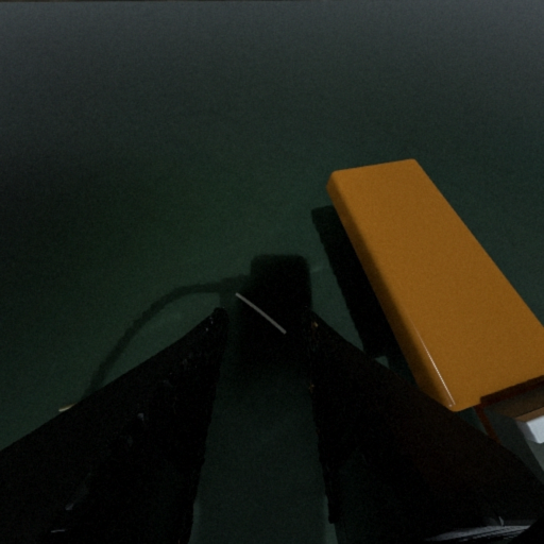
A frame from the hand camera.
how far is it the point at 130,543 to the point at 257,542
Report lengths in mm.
84 mm
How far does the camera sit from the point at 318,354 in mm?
72 mm
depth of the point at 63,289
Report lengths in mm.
118 mm
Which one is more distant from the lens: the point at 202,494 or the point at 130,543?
the point at 202,494
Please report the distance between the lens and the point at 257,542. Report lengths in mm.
79 mm
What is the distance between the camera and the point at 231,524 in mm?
81 mm
